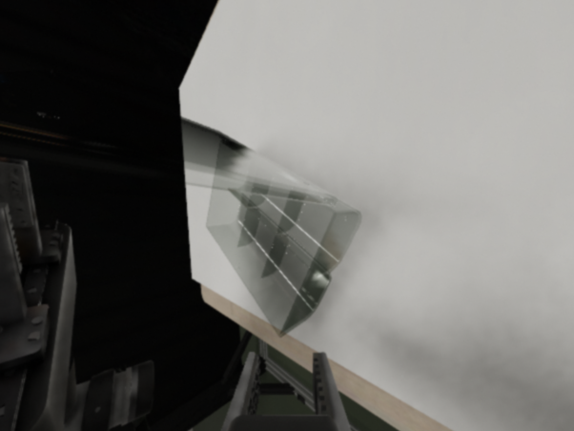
> depth of the point at (523, 59)
~86 mm
> distance from camera to the clear compartment box @ (285, 216)?
~182 mm
> Less than 200 mm between the lens and the point at (18, 168)?
Yes
> Of the point at (362, 300) and the point at (539, 236), which lies nearer to the camera?
The point at (539, 236)
> How far does the point at (33, 301) lie from the point of view of this shot?
~112 mm
> Range to the point at (386, 92)?
~131 mm
> camera to the point at (424, 157) distance pls
~117 mm
> Please estimate how far the clear compartment box @ (285, 216) lies from the point at (362, 300).
~97 mm
